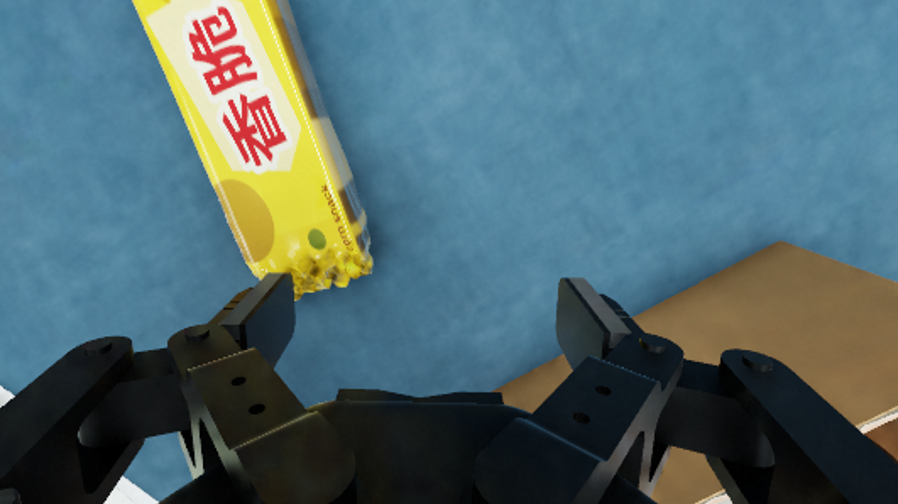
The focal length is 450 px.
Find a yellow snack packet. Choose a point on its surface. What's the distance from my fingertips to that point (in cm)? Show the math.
Where the fingertips would meet: at (424, 296), depth: about 15.1 cm
Yellow snack packet: at (301, 227), depth: about 21.5 cm
Forward = object depth - fingertip depth = 21.5 - 15.1 = 6.4 cm
Right of the fingertips: about -5.8 cm
Down from the fingertips: about -1.8 cm
Straight-line distance = sqrt(forward^2 + right^2 + down^2) = sqrt(6.4^2 + (-5.8)^2 + (-1.8)^2) = 8.8 cm
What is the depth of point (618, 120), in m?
0.250
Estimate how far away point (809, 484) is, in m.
0.067
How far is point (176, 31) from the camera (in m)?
0.197
